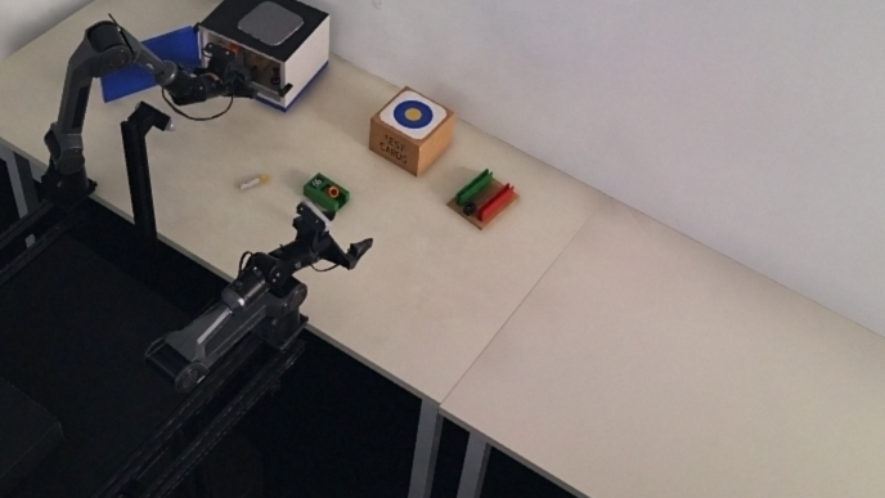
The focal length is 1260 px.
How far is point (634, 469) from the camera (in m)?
2.437
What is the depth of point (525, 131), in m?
2.940
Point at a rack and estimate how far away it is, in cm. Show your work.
Pixel: (485, 189)
Edge pixels: (469, 182), (497, 216)
Size in pixels = sqrt((497 - 469)**2 + (216 - 182)**2) = 44 px
Actual size ~ 9.9 cm
Distance = focal length * actual size / size in pixels = 1260 * 9.9 / 44 = 283.5 cm
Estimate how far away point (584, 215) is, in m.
2.863
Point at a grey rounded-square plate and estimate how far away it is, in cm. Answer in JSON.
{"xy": [277, 26], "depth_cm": 297.0}
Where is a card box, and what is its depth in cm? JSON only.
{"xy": [387, 142], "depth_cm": 289.8}
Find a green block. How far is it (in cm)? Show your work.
Pixel: (320, 188)
Edge pixels: (308, 181), (344, 205)
Size in pixels = sqrt((344 - 308)**2 + (205 - 181)**2) = 43 px
Actual size ~ 9.8 cm
Distance = focal length * actual size / size in pixels = 1260 * 9.8 / 43 = 287.2 cm
